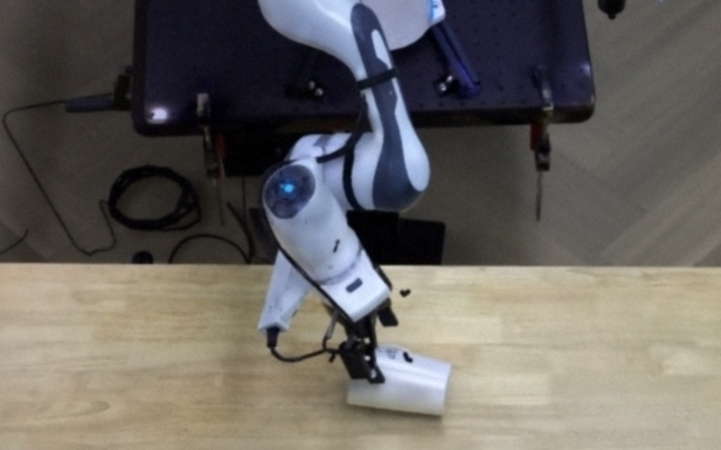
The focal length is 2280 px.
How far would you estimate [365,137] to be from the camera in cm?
280.8

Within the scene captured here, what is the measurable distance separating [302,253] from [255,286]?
416 mm

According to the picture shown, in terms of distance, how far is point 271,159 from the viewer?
4210 millimetres

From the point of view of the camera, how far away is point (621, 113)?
435.5 centimetres

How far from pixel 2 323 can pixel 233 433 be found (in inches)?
14.76

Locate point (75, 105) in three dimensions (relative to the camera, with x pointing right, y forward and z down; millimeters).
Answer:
(-439, 3504, -184)

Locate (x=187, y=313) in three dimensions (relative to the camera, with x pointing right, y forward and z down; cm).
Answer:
(-24.0, 315.5, 12.3)

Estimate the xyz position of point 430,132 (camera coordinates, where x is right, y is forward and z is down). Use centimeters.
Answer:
(13.3, 432.6, -17.5)

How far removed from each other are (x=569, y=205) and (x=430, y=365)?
1.254m

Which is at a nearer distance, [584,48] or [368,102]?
[368,102]

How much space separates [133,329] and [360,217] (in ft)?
1.848

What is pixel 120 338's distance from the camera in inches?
123.14

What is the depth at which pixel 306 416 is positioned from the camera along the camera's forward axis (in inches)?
119.68

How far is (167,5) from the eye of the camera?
345.0cm

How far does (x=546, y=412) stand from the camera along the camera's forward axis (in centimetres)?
304.3

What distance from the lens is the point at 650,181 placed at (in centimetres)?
424.1

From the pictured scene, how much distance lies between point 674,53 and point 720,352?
1.453 m

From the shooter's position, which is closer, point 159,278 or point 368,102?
point 368,102

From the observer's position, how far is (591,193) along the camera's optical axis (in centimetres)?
422.3

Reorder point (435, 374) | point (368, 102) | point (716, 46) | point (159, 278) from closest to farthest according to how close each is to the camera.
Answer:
point (368, 102)
point (435, 374)
point (159, 278)
point (716, 46)

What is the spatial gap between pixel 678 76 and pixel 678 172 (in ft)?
0.826

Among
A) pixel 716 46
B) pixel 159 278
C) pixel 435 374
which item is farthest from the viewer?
pixel 716 46

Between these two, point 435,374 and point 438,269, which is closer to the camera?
point 435,374
